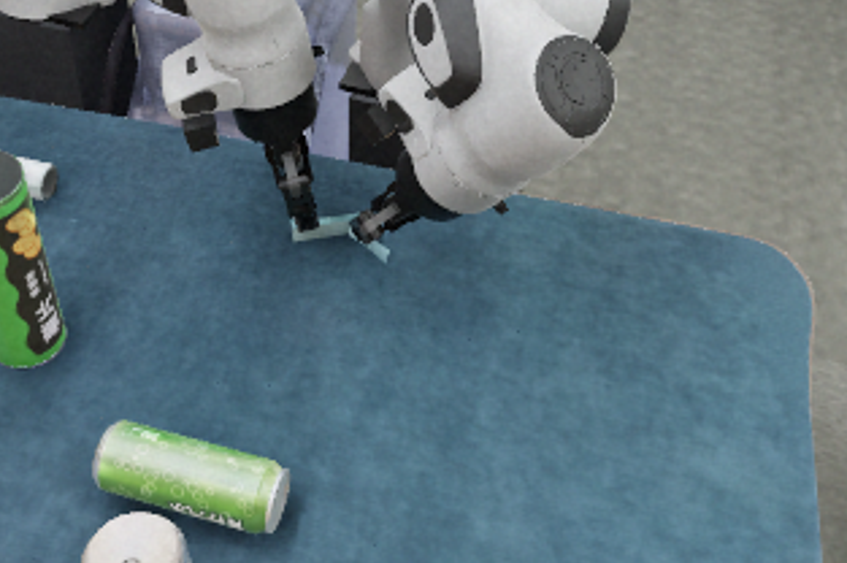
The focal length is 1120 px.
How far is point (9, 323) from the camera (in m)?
0.946
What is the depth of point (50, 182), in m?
1.149
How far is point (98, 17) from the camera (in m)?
1.419
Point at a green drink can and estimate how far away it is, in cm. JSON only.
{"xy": [234, 475], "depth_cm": 85.2}
